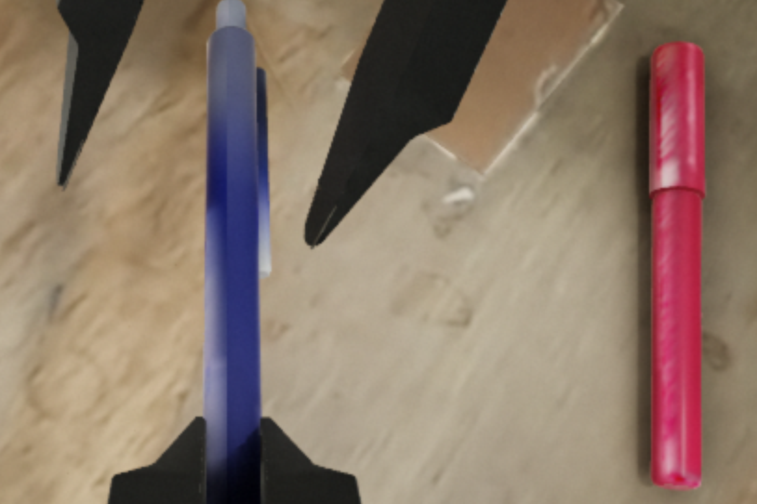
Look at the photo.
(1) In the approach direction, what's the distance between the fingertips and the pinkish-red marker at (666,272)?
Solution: 15.9cm ahead.
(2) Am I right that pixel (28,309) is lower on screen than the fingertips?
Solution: No.
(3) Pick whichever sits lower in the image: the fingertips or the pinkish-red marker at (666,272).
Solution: The fingertips are lower in the image.
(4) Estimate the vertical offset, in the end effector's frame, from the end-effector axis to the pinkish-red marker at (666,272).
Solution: Shift 3.2cm down.
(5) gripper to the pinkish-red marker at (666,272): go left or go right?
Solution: Right.
